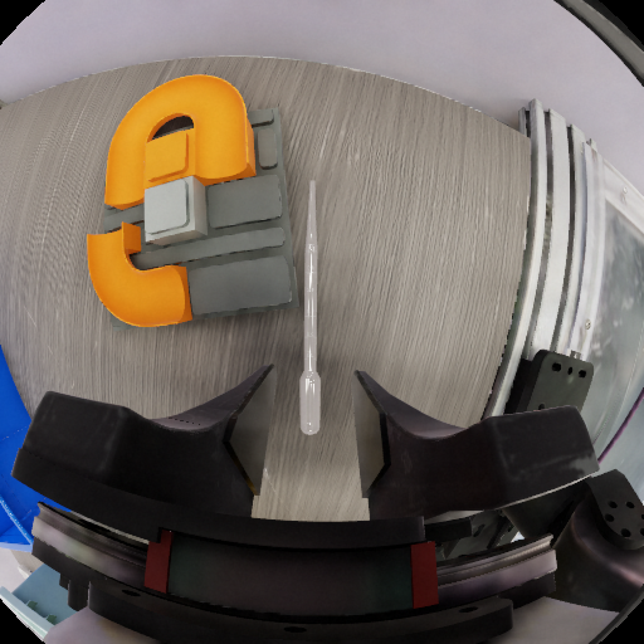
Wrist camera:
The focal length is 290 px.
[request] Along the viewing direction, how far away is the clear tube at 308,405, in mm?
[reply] 166 millimetres from the camera.
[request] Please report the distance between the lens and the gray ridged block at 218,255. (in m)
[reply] 0.157 metres from the camera.
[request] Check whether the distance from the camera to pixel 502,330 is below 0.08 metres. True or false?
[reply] false
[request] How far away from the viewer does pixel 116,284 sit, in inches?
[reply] 6.0 inches or so.
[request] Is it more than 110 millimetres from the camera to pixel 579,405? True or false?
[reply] true
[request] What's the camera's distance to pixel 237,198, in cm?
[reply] 15.0 centimetres from the camera.
